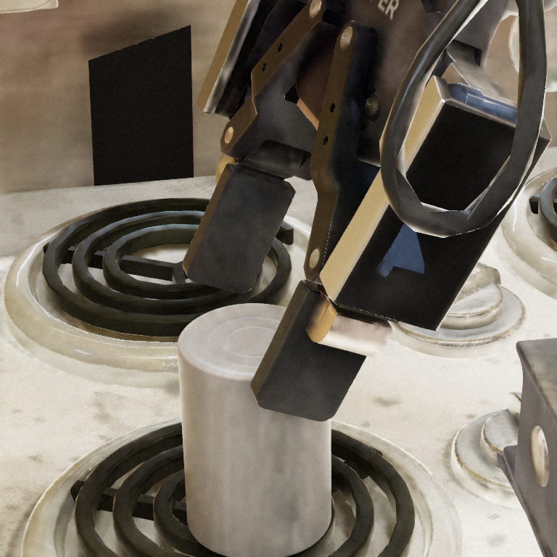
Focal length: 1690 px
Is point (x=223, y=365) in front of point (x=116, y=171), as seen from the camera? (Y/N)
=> Y
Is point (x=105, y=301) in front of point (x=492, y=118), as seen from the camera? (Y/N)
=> N
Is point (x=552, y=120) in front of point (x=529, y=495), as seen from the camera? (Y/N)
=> N
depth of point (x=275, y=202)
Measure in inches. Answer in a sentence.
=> Measured from the camera, point (x=275, y=202) is 19.6 in away.
